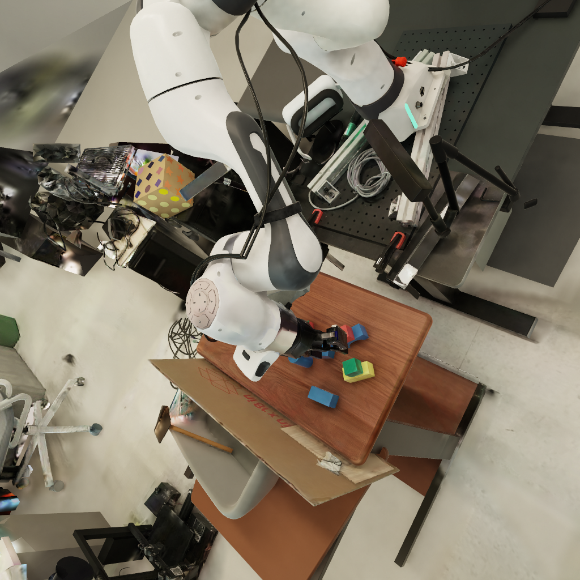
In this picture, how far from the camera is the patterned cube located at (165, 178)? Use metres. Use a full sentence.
The distance from the camera to the patterned cube located at (165, 178) is 2.00 m.
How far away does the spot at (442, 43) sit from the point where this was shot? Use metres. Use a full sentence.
The spot at (442, 43) has a depth from the camera of 1.21 m.
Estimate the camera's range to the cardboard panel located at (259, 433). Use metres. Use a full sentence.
The z-distance from the camera to the cardboard panel located at (259, 433) is 0.99 m.
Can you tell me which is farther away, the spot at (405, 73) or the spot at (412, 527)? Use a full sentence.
In this photo, of the spot at (405, 73) and the spot at (412, 527), the more distant one is the spot at (412, 527).
